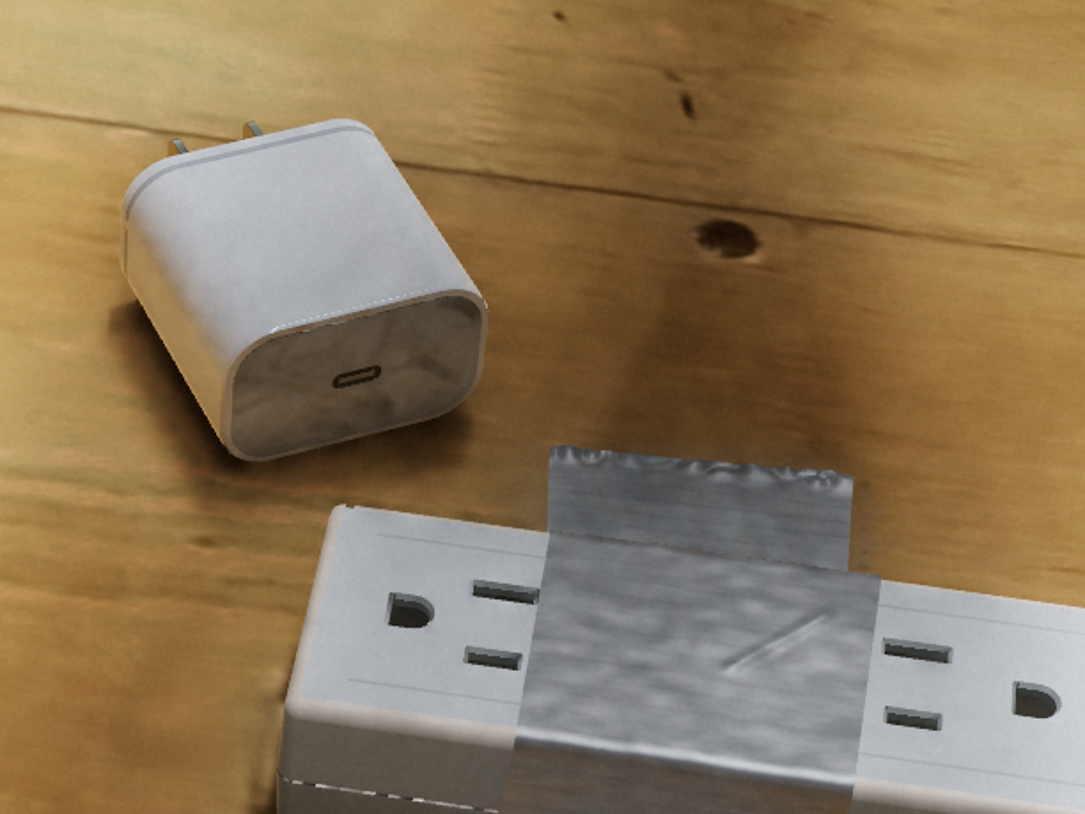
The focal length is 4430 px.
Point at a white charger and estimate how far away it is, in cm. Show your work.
Location: (256, 270)
Edges: (222, 145), (387, 430)
Size in pixels = √((387 − 222)² + (430 − 145)²) = 329 px
True size ≈ 5.0 cm
Depth = focal length × true size / size in pixels = 4430 × 5.0 / 329 = 67.3 cm
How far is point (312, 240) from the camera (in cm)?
65.8
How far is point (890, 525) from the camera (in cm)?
65.5
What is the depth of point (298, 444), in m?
0.659
